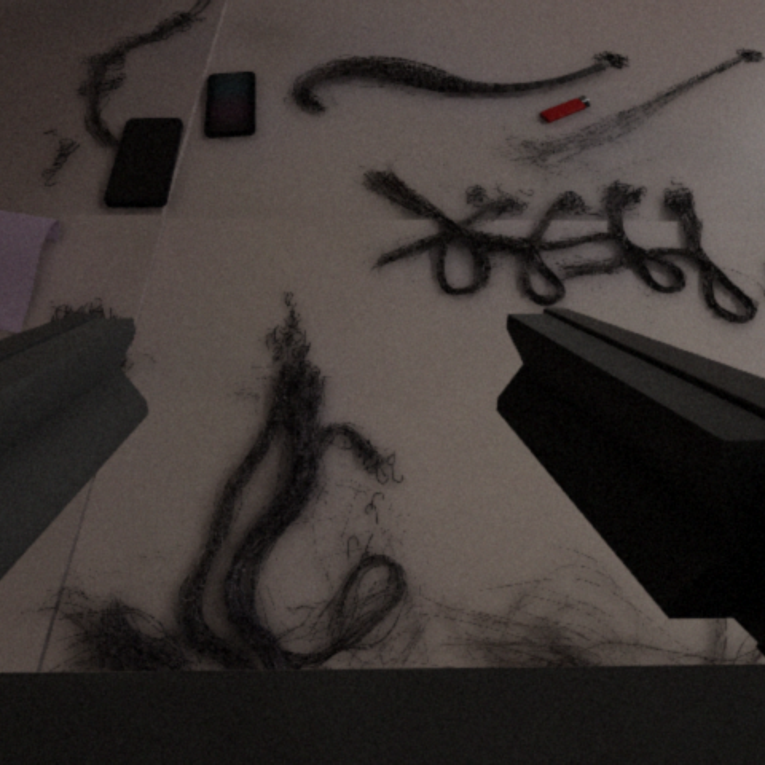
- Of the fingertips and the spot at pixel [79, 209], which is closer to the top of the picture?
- The spot at pixel [79, 209].
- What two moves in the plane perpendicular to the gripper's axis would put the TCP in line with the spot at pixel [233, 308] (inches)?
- 4.2 inches left; 2.8 inches down.
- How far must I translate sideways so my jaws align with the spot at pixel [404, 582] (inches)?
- 2.5 inches right.
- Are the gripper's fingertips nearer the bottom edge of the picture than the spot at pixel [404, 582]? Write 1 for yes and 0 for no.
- 0.
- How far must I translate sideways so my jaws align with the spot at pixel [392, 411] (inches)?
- 2.5 inches right.
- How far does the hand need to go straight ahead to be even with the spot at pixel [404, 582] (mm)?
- 209 millimeters.
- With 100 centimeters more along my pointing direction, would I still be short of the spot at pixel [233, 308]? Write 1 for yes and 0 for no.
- 0
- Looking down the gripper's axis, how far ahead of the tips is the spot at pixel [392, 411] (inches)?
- 12.7 inches.
